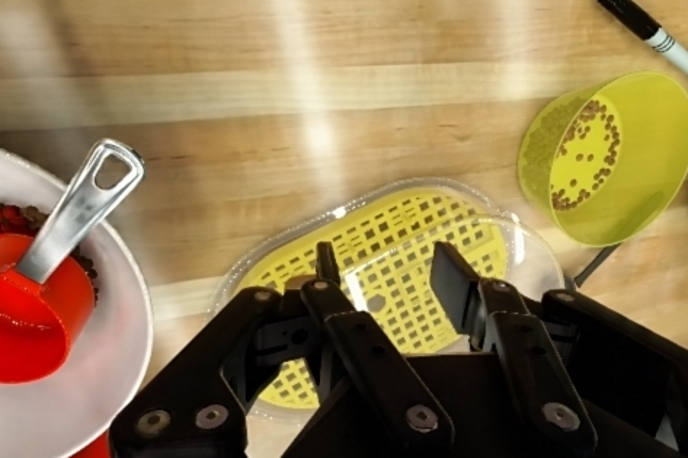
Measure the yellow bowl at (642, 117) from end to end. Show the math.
Physical span ≈ 12.0 cm
Edge pixels: (545, 217), (679, 84)
Span in pixels = √((679 − 545)² + (217 − 84)²) = 189 px
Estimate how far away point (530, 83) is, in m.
0.278
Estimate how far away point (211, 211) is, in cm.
25.0
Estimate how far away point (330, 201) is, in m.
0.268
